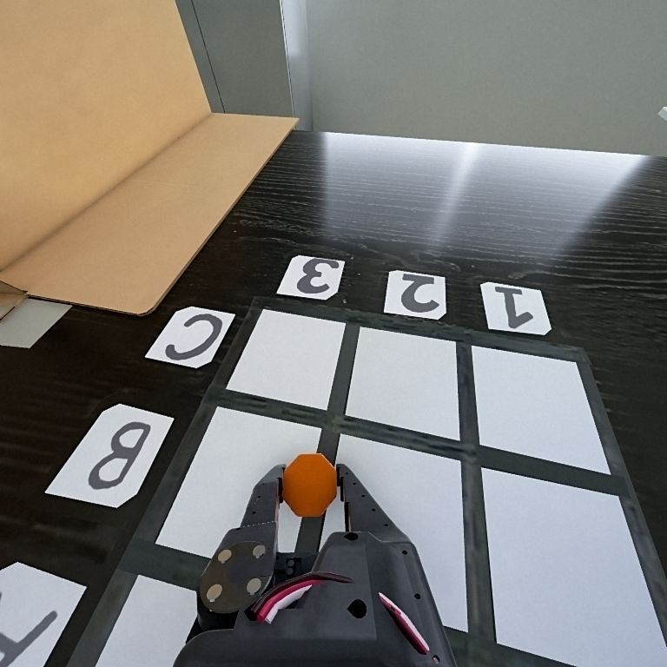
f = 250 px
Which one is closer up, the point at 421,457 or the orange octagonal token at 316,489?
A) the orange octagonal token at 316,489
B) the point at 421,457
A) the orange octagonal token at 316,489
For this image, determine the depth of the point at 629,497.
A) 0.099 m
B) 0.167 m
B) 0.167 m
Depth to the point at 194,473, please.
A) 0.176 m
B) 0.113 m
A) 0.176 m
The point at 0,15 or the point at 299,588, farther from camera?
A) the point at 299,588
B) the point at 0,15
B) the point at 0,15
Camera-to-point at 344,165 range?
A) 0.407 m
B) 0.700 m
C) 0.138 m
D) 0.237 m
A) 0.407 m
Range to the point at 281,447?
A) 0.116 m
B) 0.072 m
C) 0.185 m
C) 0.185 m
